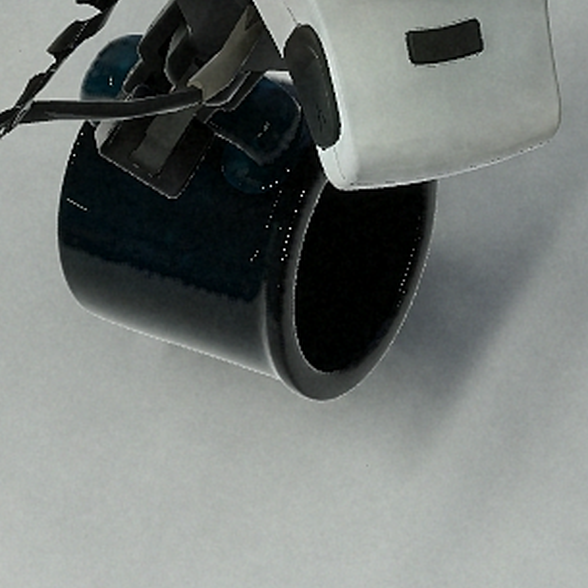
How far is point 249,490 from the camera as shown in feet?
3.845

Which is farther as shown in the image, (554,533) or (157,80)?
(554,533)

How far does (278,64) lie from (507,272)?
26.7 centimetres

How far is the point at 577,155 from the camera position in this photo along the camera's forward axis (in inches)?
48.23

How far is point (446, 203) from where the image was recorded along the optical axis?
122.0 cm

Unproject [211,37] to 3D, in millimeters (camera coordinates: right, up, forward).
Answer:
(-23, 72, 955)

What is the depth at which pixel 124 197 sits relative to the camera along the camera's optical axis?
1.104 meters

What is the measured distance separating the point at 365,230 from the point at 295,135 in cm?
9.6

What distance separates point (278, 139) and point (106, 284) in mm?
90

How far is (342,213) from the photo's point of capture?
116.7 cm

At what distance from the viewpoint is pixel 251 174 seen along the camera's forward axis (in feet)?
3.541

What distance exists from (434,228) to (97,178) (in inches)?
6.17

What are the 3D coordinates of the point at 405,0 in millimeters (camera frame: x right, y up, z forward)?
(29, 76, 883)

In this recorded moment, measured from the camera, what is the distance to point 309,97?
0.894 meters

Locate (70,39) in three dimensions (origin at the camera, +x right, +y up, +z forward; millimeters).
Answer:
(-50, 57, 752)

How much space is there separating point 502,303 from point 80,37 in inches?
18.42

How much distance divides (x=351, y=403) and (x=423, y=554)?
63 mm

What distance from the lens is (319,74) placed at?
2.905 ft

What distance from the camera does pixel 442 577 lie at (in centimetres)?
115.1

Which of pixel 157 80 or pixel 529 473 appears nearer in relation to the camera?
pixel 157 80
